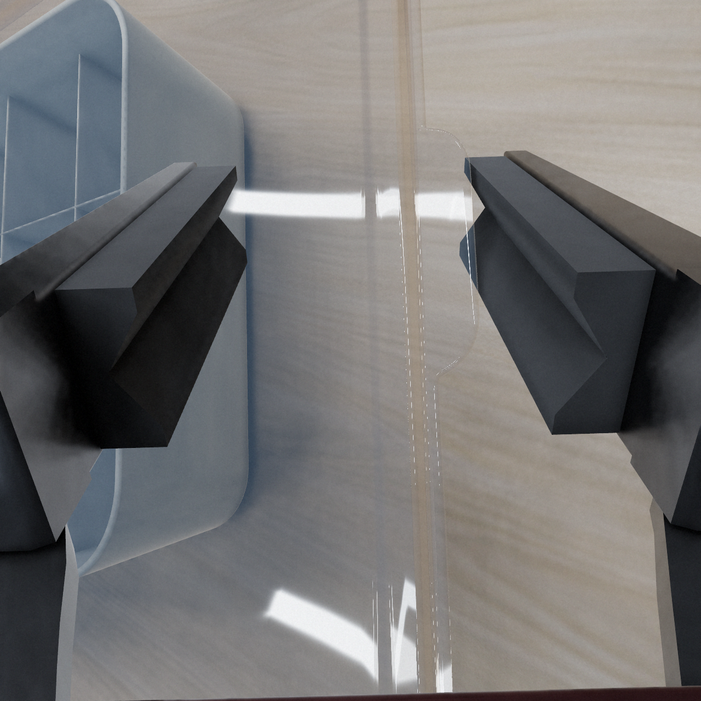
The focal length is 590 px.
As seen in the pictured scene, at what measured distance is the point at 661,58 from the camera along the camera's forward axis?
20.4cm

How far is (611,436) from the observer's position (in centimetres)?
19.9

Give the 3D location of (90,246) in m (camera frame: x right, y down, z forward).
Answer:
(-0.029, -0.012, 0.066)

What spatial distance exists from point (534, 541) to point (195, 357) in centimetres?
16.9

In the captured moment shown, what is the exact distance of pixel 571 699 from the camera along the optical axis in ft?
0.063

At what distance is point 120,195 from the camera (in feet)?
0.288

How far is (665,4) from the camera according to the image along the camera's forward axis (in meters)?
0.205

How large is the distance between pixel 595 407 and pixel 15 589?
59 mm

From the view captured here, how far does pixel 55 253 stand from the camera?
6.4 centimetres

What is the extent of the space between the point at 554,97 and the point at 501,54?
0.102 feet

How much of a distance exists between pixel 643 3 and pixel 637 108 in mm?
39

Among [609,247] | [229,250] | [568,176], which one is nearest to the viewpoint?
[609,247]

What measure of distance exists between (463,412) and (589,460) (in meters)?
0.048

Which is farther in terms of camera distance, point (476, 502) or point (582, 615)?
point (476, 502)

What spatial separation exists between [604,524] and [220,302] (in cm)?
16.2

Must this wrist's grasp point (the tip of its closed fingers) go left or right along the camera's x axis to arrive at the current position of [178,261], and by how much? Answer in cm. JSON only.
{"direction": "left", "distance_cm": 2.2}

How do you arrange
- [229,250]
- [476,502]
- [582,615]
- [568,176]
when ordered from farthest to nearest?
[476,502] > [582,615] > [229,250] > [568,176]

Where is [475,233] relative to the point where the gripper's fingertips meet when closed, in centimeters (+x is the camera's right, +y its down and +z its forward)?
(2.4, 0.6, -0.4)

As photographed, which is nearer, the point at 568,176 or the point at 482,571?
the point at 568,176

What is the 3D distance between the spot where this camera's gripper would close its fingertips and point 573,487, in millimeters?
138

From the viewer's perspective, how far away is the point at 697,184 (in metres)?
0.194

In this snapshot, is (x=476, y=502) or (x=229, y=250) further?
(x=476, y=502)

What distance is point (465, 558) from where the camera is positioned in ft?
0.722

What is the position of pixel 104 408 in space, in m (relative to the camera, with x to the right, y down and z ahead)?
(-0.027, 0.006, 0.063)

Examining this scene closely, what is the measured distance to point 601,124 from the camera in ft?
0.696

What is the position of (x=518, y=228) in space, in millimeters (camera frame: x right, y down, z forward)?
(22, -16, 76)

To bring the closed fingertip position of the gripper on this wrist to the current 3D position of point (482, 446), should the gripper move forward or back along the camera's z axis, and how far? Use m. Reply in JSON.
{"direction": "forward", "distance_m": 0.105}
